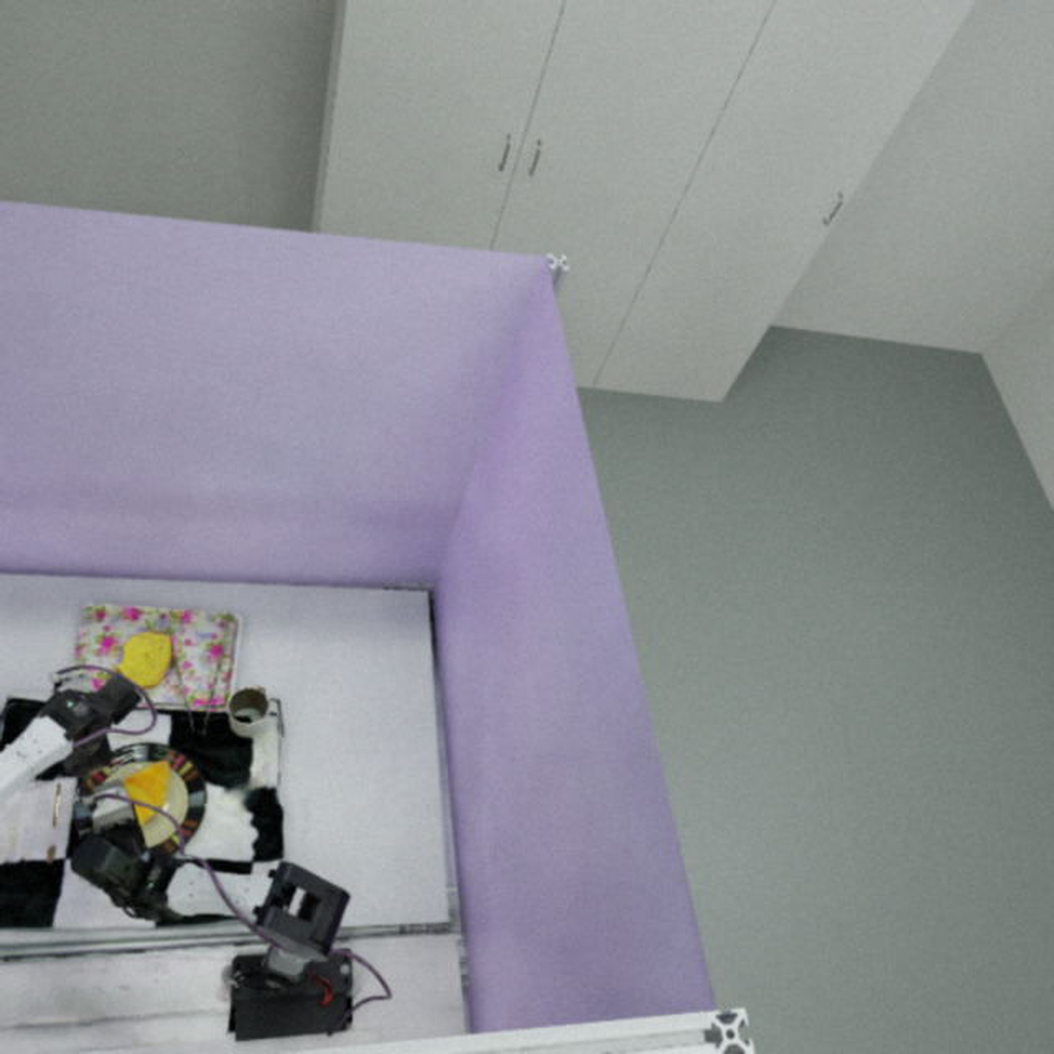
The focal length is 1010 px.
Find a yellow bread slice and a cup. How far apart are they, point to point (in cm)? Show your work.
Yellow bread slice: at (142, 667), depth: about 194.1 cm
Cup: at (257, 694), depth: about 192.6 cm
Gap in the image plane: about 23.1 cm
Depth gap = 194.1 - 192.6 = 1.5 cm
Distance = sqrt(gap in the image plane^2 + depth gap^2) = sqrt(23.1^2 + 1.5^2) = 23.1 cm
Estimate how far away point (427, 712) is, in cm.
207.8
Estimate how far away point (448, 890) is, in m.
1.907
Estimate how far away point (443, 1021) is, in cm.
175.0
